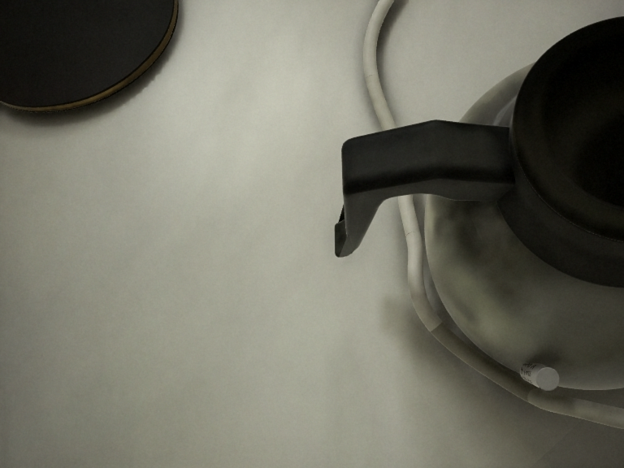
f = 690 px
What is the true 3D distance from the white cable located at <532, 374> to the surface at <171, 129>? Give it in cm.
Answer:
Roughly 30.0 centimetres in a straight line.
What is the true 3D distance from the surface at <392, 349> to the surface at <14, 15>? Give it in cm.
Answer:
Roughly 38.4 centimetres in a straight line.
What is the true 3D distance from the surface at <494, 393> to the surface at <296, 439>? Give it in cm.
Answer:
Roughly 11.8 centimetres in a straight line.
